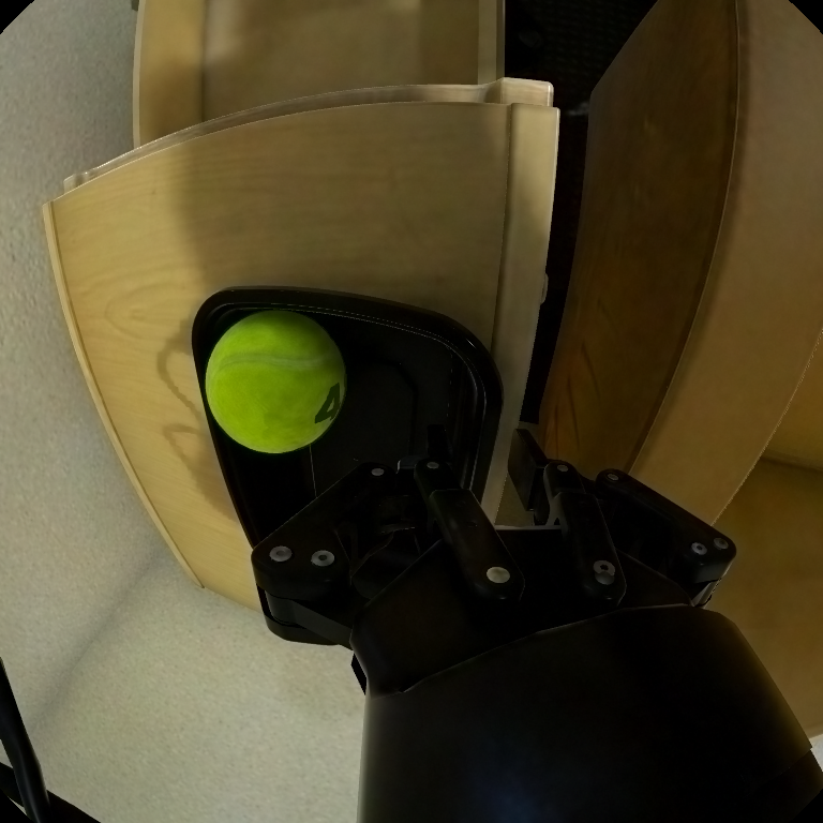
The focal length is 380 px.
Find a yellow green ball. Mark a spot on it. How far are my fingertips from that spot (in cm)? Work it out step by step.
Where the fingertips would meet: at (476, 443), depth ≈ 17.5 cm
Yellow green ball: at (273, 406), depth ≈ 14.2 cm
Forward = object depth - fingertip depth = 14.2 - 17.5 = -3.3 cm
Right of the fingertips ≈ -8.3 cm
Down from the fingertips ≈ -1.7 cm
Total distance = sqrt(forward^2 + right^2 + down^2) = sqrt((-3.3)^2 + (-8.3)^2 + (-1.7)^2) = 9.1 cm
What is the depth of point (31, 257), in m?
0.240
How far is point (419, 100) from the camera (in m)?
0.146
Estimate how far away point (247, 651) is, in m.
0.410
